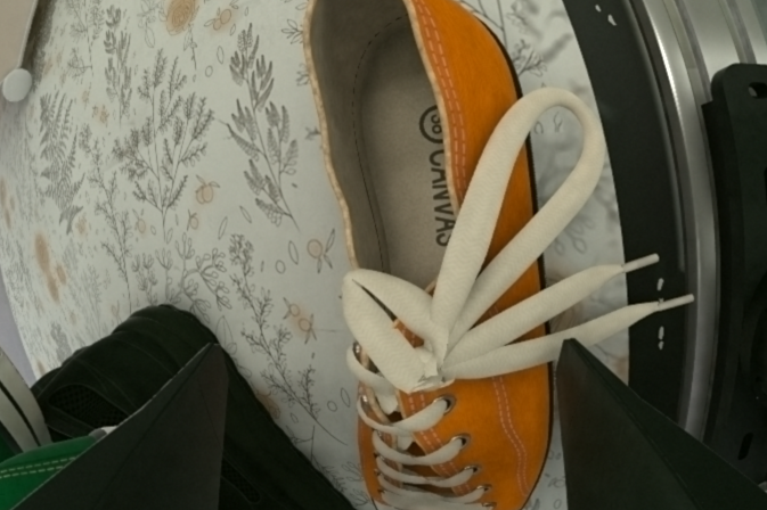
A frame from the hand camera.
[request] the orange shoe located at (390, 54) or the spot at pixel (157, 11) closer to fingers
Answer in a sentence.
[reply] Looking at the orange shoe located at (390, 54) and the spot at pixel (157, 11), the one closer to the robot's fingers is the orange shoe located at (390, 54).
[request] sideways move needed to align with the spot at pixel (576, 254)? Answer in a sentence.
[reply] Centering the tool tip on the spot at pixel (576, 254) calls for a sideways translation of 73mm right.
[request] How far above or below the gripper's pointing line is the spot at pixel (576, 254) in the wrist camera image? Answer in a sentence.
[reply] In the wrist camera image, the vertical offset of the spot at pixel (576, 254) from the gripper's pointing line is 21mm up.
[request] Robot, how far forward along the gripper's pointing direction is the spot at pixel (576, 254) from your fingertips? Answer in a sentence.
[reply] Ignoring sideways offset, the spot at pixel (576, 254) is ahead of the fingertips along the approach axis by 55mm.
